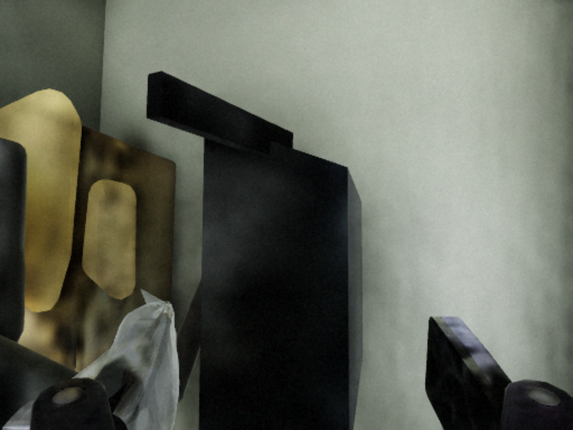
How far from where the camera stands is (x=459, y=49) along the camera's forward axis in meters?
0.28

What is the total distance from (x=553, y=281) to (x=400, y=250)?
89mm

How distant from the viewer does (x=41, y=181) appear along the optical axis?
20.0 cm

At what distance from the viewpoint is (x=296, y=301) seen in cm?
14.4

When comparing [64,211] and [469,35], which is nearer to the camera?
[64,211]

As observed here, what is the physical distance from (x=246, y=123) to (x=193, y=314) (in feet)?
0.47

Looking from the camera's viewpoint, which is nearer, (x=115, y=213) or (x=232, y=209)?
(x=232, y=209)

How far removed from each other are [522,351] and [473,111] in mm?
147

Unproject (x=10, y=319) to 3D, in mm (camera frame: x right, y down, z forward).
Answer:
(-84, 32, 136)

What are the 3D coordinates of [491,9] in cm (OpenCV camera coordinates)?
(12.9, -12.9, 27.9)

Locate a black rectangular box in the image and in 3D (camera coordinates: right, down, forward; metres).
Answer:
(264, 206), at (-0.007, -0.003, 0.145)

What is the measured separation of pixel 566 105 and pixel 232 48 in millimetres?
217

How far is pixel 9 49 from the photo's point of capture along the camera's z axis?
0.25 m

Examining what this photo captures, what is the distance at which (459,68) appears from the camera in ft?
0.92

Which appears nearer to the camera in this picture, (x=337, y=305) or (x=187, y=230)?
(x=337, y=305)

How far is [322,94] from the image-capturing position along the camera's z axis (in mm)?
297

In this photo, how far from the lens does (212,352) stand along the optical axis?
137 millimetres

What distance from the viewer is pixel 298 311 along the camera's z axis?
0.14 meters
